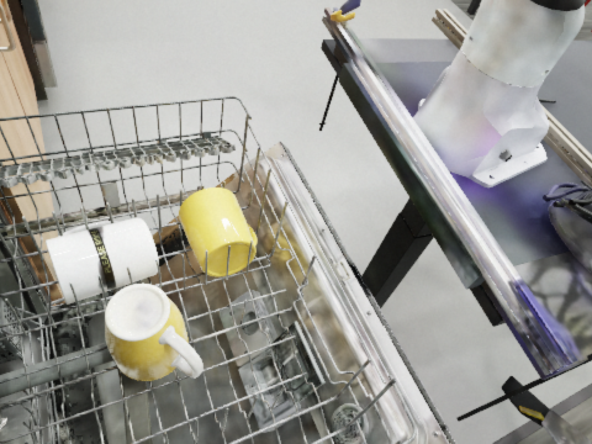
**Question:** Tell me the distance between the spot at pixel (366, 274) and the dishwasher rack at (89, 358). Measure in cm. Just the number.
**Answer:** 62.2

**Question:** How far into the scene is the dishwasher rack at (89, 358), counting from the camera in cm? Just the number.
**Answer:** 56.2

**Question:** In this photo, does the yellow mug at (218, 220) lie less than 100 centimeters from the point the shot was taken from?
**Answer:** yes

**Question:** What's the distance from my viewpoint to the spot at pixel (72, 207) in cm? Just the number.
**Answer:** 138.3

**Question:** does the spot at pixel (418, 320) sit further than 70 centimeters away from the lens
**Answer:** yes

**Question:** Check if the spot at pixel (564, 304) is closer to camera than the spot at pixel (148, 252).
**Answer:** yes

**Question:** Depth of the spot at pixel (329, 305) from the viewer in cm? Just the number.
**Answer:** 63.2

